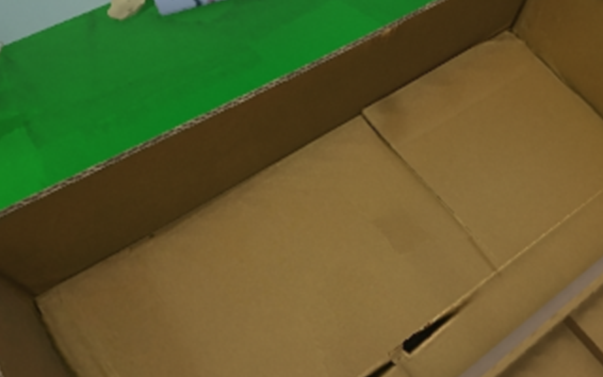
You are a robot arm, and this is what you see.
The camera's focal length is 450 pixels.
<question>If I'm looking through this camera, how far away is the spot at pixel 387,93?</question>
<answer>36.8 centimeters.</answer>
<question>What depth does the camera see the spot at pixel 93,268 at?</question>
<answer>29.7 centimeters.</answer>
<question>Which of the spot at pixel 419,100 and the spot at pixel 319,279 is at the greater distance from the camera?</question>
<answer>The spot at pixel 419,100.</answer>
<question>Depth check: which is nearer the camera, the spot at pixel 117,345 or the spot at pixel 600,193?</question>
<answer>The spot at pixel 117,345.</answer>
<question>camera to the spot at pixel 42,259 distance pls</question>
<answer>26.8 centimeters.</answer>
